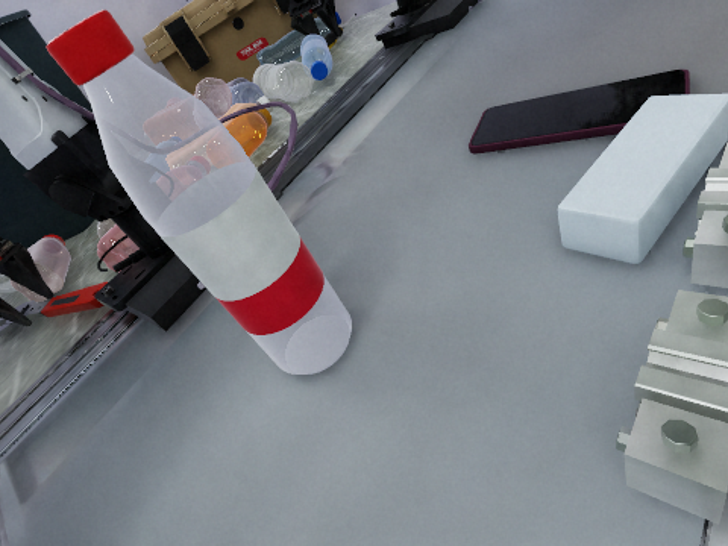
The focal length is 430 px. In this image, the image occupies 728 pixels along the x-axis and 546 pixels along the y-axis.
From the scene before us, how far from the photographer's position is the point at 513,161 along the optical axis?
36.7cm

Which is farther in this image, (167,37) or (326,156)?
(167,37)

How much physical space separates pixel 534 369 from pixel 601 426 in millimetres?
40

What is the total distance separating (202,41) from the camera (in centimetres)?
100.5

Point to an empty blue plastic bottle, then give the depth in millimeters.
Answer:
(314, 52), 763 millimeters

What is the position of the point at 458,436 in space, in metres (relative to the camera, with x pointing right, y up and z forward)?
(0.047, -0.083, 0.221)

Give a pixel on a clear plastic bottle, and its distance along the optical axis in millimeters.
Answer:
(293, 84), 745 millimeters

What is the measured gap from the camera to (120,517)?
0.263 m

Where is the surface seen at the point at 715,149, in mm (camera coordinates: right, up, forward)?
(211, 75, 276)

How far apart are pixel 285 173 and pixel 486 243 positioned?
1.032 ft

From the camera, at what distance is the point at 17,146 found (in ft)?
1.238

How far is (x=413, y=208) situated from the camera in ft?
1.235

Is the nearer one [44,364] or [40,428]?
[40,428]

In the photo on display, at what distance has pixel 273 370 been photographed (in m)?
0.303

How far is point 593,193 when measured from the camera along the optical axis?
0.838 feet

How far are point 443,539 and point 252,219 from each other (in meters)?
0.171

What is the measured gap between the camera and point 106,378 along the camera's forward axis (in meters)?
0.381

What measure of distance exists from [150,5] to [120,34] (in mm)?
1251

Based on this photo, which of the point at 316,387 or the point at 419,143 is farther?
the point at 419,143
